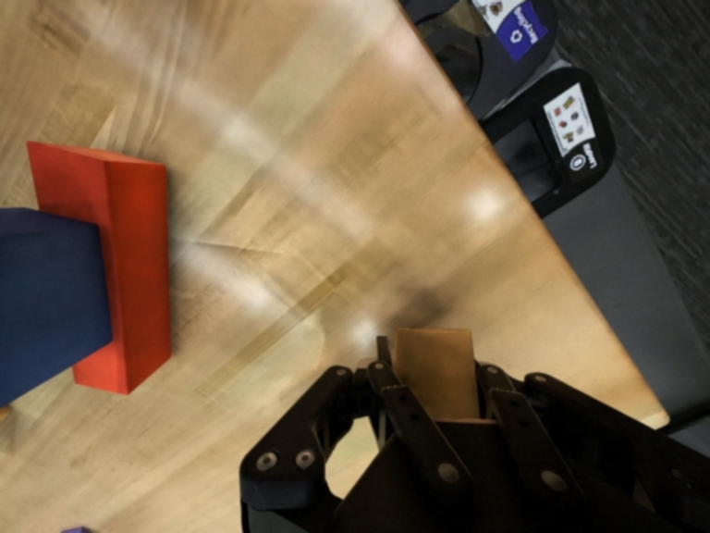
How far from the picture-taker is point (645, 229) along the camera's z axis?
1.054 meters

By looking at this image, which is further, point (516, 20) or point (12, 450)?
point (516, 20)

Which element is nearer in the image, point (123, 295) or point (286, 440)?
point (286, 440)

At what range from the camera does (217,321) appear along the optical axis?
7.06 inches

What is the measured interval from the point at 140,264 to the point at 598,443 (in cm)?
23.4

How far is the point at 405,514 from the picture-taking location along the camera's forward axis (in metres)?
0.054

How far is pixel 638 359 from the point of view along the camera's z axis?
1.298 metres

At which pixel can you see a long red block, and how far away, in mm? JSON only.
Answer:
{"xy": [84, 183], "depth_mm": 112}

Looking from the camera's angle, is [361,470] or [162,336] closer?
[162,336]

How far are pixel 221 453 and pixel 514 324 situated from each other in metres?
0.294

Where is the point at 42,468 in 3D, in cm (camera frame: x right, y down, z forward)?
(-33.9, 21.9, 25.0)

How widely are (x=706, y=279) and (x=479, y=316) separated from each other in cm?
189.3

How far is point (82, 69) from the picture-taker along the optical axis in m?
0.129

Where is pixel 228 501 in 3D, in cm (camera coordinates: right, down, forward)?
(-13.9, 25.8, 25.4)

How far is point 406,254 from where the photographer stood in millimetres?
155

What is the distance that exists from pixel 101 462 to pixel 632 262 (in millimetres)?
1833

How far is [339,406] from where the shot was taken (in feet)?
0.340

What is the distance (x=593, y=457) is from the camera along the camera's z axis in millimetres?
83
